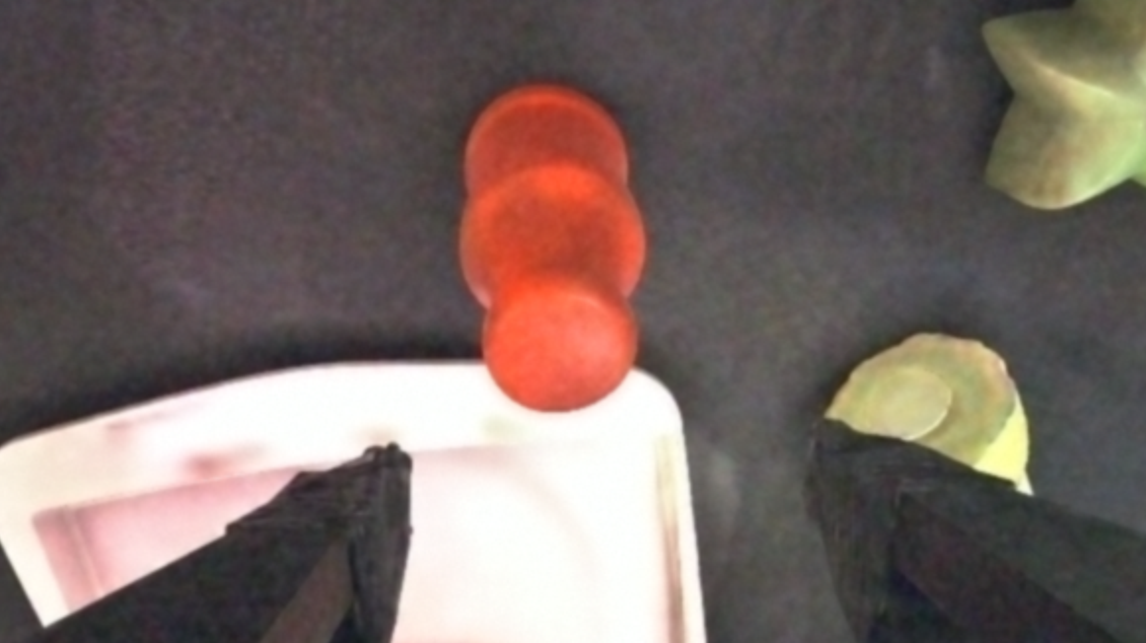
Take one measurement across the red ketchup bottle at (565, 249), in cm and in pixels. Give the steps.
Actual size ≈ 2.9 cm
Edges: (460, 249), (644, 249)
Apparent size = 644 − 460 = 184 px
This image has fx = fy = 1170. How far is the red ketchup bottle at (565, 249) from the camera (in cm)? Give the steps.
Depth = focal length × actual size ÷ apparent size = 1170 × 2.9 ÷ 184 = 18.4 cm
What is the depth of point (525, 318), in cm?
15.4
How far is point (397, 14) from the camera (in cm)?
20.5
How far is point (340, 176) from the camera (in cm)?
22.1
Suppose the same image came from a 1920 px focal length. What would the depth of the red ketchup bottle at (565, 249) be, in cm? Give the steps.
Depth = focal length × actual size ÷ apparent size = 1920 × 2.9 ÷ 184 = 30.3 cm
